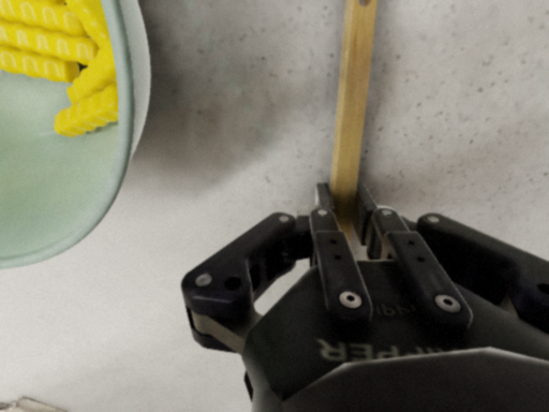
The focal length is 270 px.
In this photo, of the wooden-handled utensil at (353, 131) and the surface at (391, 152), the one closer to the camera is the wooden-handled utensil at (353, 131).
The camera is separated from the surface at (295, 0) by 13 cm.
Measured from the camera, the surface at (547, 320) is 8 cm away.
